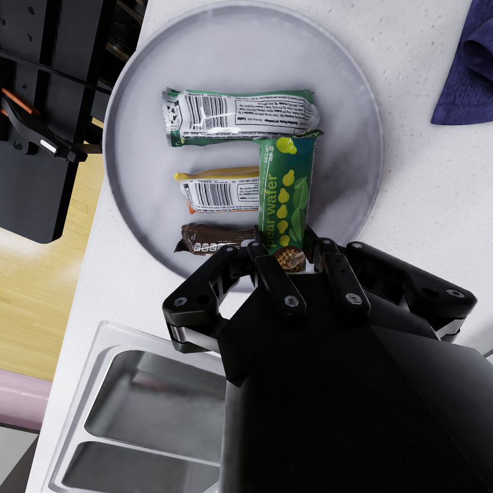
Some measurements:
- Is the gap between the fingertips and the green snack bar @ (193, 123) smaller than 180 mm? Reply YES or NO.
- YES
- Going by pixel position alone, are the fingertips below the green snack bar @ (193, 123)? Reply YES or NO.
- YES
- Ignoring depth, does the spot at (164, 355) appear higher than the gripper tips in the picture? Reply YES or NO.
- NO
